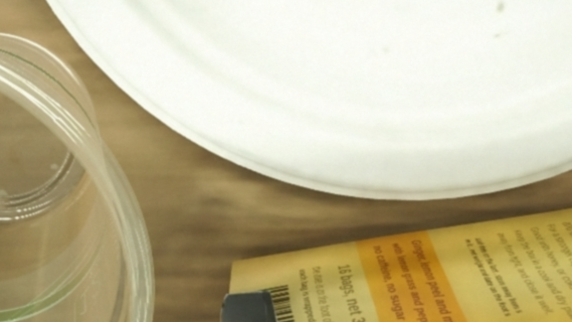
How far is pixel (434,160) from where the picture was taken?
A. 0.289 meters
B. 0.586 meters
A.
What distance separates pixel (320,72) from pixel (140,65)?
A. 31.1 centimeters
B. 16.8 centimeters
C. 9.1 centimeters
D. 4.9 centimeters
D.
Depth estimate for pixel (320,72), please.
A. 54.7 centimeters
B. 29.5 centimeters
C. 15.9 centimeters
B.
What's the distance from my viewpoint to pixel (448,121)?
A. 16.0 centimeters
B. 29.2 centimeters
B.
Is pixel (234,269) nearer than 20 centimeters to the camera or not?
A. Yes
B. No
B.
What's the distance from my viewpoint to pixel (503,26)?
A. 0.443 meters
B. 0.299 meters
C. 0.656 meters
B.
